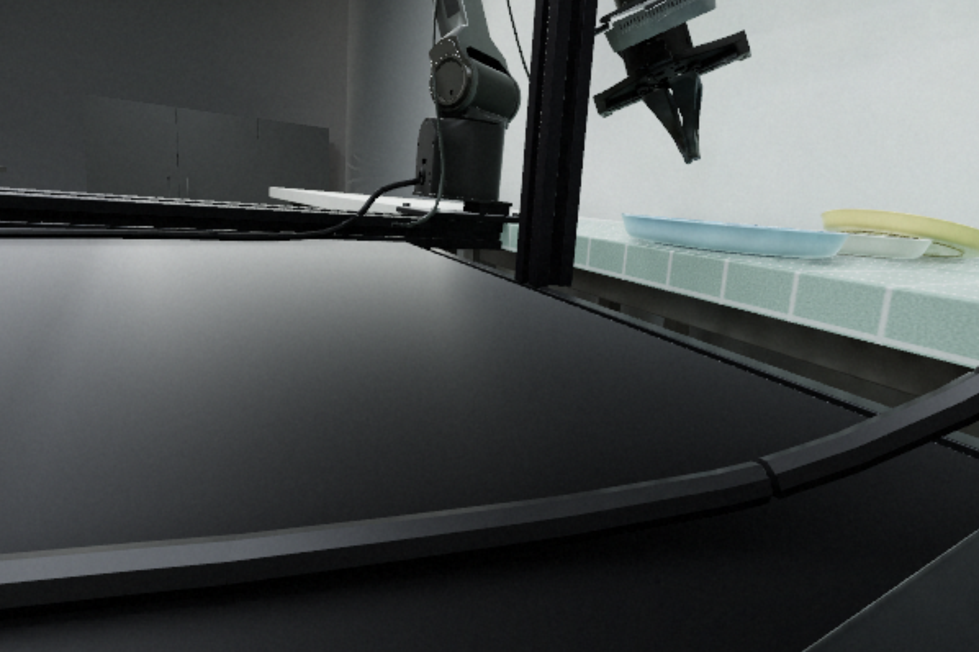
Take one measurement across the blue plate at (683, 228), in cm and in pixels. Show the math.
Physical size ≈ 16.1 cm
Edge pixels: (625, 228), (841, 248)
Size in pixels = √((841 − 625)² + (248 − 228)²) = 217 px
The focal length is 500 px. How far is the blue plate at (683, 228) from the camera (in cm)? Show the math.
Distance = focal length × physical size ÷ size in pixels = 500 × 16.1 ÷ 217 = 37.1 cm
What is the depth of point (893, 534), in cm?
8.4
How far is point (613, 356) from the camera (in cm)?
17.3
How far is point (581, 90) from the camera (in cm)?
32.6
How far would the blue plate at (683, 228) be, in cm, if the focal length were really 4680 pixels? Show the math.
Distance = focal length × physical size ÷ size in pixels = 4680 × 16.1 ÷ 217 = 347.2 cm
